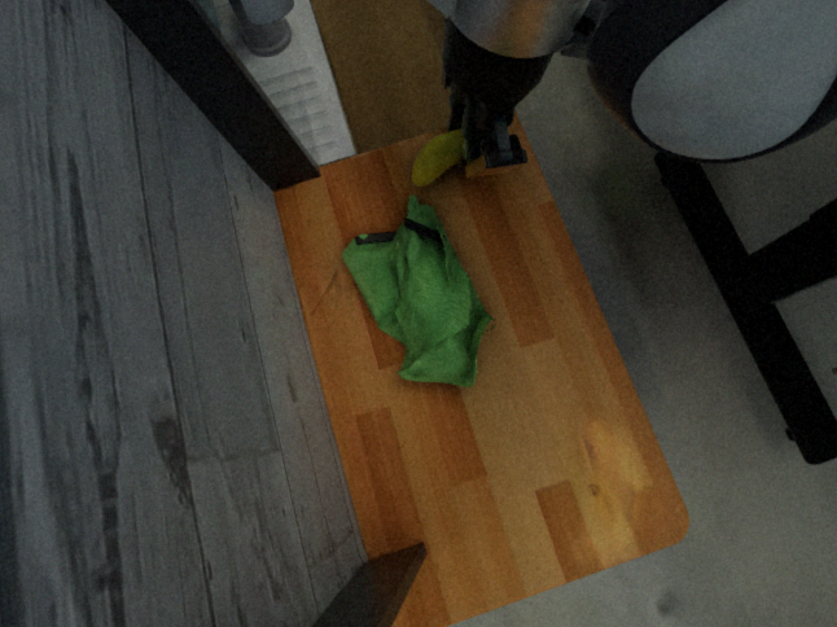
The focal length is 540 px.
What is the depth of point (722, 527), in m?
0.917
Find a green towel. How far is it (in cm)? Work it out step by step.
Pixel: (403, 273)
Edge pixels: (377, 325), (468, 276)
Size in pixels = √((468 − 377)² + (325 − 276)²) = 103 px
True size ≈ 9.1 cm
Distance from the camera = focal length × true size ÷ size in pixels = 540 × 9.1 ÷ 103 = 47.7 cm
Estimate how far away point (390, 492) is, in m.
0.426
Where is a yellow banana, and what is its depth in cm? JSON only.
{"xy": [445, 154], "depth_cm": 48.4}
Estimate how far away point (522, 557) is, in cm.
40.9
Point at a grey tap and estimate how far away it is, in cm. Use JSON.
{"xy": [263, 8], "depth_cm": 39.7}
